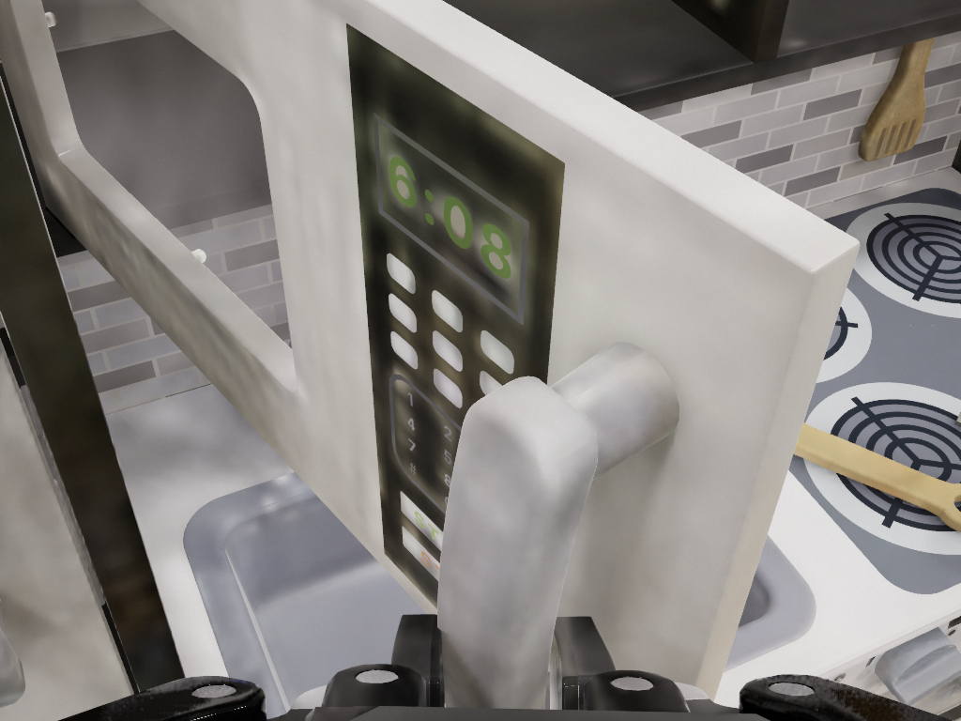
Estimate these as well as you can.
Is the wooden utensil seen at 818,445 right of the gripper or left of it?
Right
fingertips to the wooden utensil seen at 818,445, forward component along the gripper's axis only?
~15.3 in
